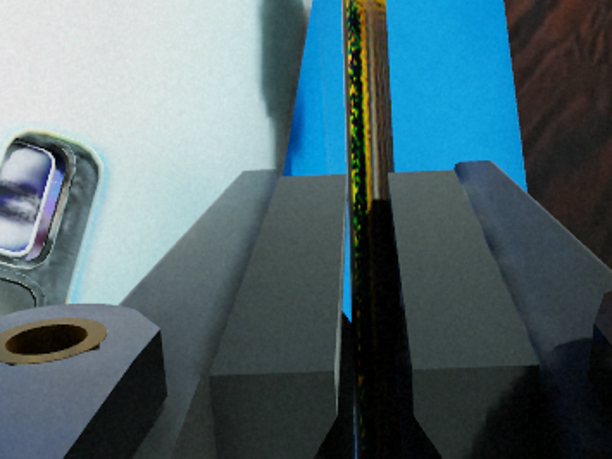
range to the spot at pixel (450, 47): 19.5 centimeters
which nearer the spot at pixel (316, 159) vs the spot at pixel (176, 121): the spot at pixel (176, 121)
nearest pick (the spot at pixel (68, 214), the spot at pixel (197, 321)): the spot at pixel (197, 321)
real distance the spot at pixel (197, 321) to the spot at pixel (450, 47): 14.4 centimeters
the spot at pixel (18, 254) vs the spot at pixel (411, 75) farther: the spot at pixel (411, 75)
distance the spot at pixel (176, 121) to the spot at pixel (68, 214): 2.3 centimeters
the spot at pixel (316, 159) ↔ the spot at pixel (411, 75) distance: 3.2 centimeters
